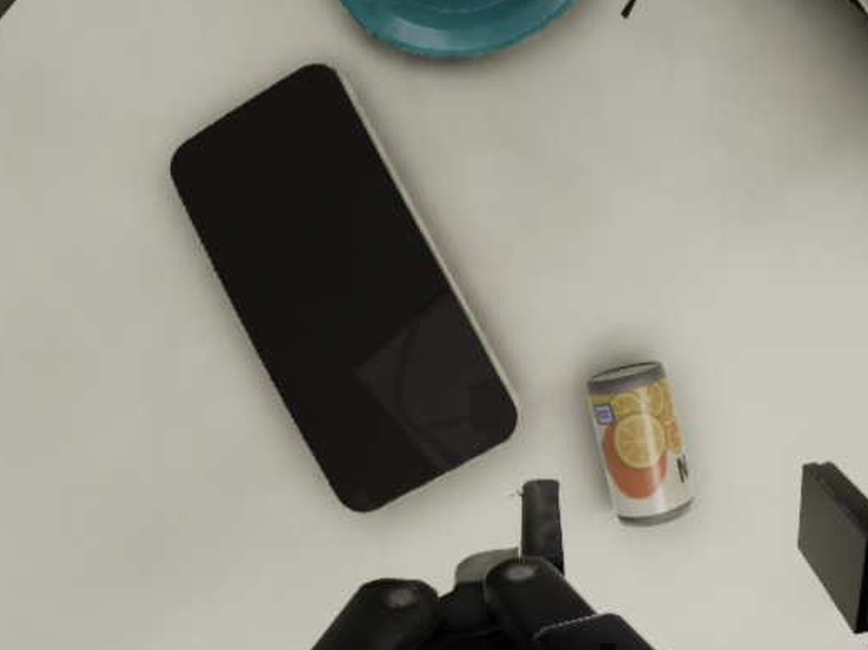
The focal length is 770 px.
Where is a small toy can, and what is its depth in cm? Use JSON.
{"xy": [638, 393], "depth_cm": 24.2}
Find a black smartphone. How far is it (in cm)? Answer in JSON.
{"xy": [345, 259], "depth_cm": 25.1}
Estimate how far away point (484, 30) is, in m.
0.252
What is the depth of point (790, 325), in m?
0.270
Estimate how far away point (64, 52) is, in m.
0.258
